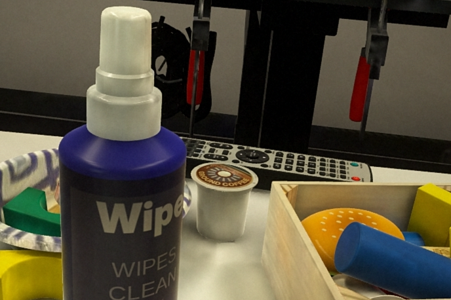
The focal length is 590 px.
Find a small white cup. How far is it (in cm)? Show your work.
Pixel: (223, 215)
Edges: (224, 162), (224, 241)
Apparent span = 241 - 162 = 79 px
Physical span ≈ 5.9 cm
Depth = focal length × physical span / apparent span = 590 × 5.9 / 79 = 44.1 cm
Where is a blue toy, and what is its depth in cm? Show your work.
Pixel: (357, 261)
Edges: (388, 290), (407, 241)
Apparent span = √((407 - 388)² + (290 - 241)²) = 53 px
Physical span ≈ 2.8 cm
Depth = focal length × physical span / apparent span = 590 × 2.8 / 53 = 31.2 cm
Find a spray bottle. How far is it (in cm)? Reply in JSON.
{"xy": [141, 204], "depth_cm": 22.0}
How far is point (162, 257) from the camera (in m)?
0.236
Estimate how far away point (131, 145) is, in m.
0.219
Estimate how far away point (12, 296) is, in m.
0.342
